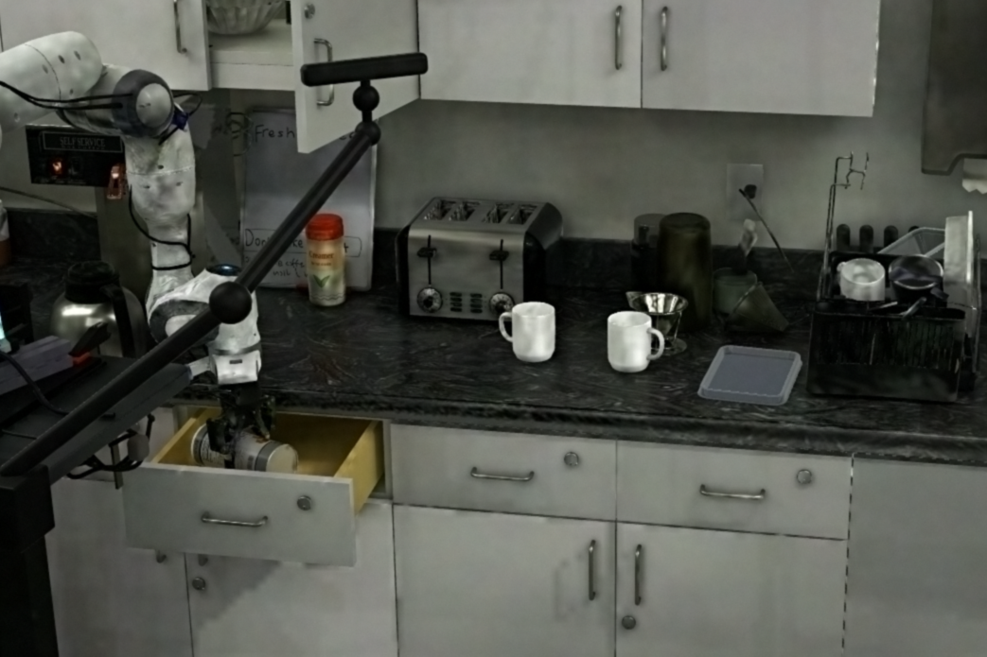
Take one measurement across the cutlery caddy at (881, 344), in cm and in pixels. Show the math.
Actual span ≈ 25.3 cm
Edges: (810, 340), (962, 350)
Span in the image = √((962 − 810)² + (350 − 340)²) = 152 px
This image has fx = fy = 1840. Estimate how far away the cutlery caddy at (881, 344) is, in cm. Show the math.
Depth = focal length × actual span ÷ span in the image = 1840 × 25.3 ÷ 152 = 306.3 cm
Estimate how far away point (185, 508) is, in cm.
306.7
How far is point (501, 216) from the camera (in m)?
3.625
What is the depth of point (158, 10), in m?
3.339
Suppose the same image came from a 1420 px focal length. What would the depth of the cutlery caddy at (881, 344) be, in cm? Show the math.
Depth = focal length × actual span ÷ span in the image = 1420 × 25.3 ÷ 152 = 236.4 cm
